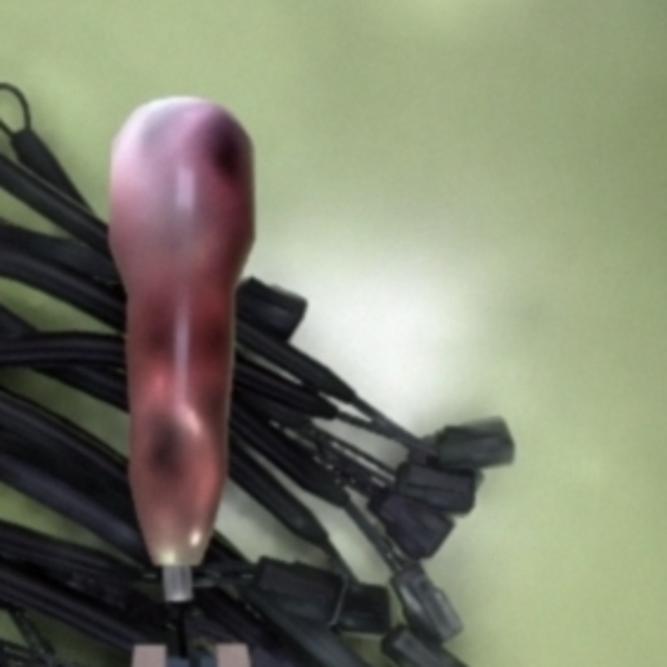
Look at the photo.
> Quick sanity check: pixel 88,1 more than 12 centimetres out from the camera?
yes
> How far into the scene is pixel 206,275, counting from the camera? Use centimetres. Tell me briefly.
Around 13.2 centimetres.
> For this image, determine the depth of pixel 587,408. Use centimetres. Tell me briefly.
Its depth is about 19.9 centimetres.
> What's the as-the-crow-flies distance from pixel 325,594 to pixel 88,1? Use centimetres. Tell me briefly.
approx 15.9 centimetres
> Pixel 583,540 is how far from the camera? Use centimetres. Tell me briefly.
It's roughly 18.9 centimetres from the lens.
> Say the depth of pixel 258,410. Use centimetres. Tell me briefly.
The depth is 17.9 centimetres.
